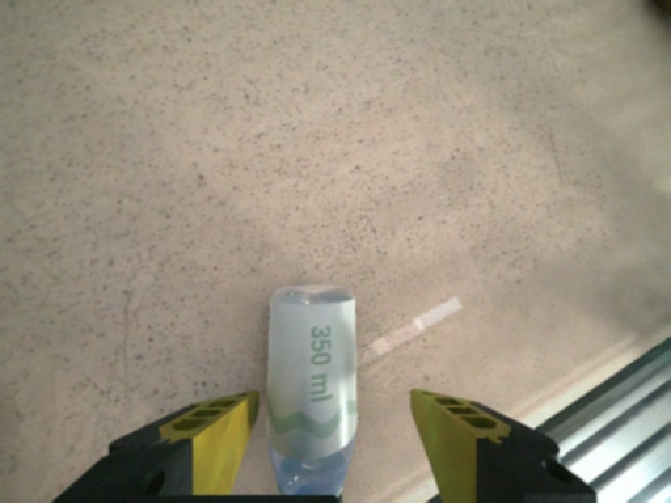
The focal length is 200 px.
Which is closer to the camera if you compare the spot at pixel (7, 56) and the bottle at (316, 439)? the bottle at (316, 439)
Which is closer to the camera if you compare the spot at pixel (180, 341) and the spot at pixel (658, 384)? the spot at pixel (180, 341)
Which is closer to the camera if you compare the spot at pixel (427, 494) and the spot at pixel (295, 9)? the spot at pixel (427, 494)
Estimate the distance from the camera to the spot at pixel (366, 245). about 17.8 cm
what is distance of the spot at pixel (422, 360) to the camera about 17.2 cm
Next, the distance between the bottle at (316, 439) and the spot at pixel (427, 494). about 13.9 cm
